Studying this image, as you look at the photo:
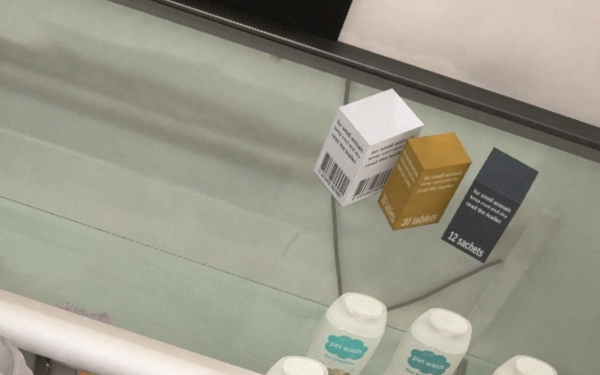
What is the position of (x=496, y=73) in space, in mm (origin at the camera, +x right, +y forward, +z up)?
(250, 1585, 145)

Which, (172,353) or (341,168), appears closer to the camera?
(172,353)

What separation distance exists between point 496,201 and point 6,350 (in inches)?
21.94

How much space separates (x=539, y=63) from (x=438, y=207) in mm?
271

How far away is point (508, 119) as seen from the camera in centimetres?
158.5

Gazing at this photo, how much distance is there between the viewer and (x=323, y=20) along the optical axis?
5.117 feet

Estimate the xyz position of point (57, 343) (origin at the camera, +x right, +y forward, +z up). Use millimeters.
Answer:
(-241, 1201, -155)

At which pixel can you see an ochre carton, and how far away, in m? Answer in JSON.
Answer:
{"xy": [434, 177], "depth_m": 1.354}

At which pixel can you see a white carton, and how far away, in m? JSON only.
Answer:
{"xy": [356, 143], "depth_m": 1.355}

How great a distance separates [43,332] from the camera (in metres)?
1.201

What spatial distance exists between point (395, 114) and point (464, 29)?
226mm

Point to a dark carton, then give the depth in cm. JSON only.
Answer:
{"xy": [491, 203], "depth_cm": 135.6}

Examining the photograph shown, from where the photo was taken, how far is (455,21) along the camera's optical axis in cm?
153.8

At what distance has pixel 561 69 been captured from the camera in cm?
156.0

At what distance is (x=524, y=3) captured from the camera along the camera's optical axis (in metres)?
1.499

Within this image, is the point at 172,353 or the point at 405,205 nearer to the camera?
the point at 172,353

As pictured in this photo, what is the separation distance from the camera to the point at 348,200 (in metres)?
1.412

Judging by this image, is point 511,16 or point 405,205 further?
point 511,16

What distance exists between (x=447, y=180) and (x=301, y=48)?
306mm

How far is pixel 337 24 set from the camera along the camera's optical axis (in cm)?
156.0
